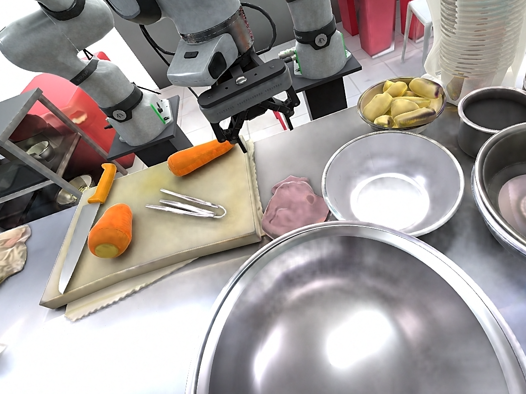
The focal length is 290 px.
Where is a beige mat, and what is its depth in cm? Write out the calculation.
Location: (115, 295)
Edge pixels: (64, 315), (186, 264)
Size in the image = sqrt((186 - 64)**2 + (315 - 264)**2) = 132 px
Physical size ~ 26.2 cm
Depth = focal length * physical size / size in the image = 290 * 26.2 / 132 = 57.6 cm
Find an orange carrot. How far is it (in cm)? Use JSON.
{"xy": [207, 150], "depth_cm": 67.5}
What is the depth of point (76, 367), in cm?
50.3
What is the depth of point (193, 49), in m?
0.353
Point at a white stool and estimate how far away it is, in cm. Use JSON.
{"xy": [421, 12], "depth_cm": 179.0}
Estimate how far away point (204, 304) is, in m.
0.515
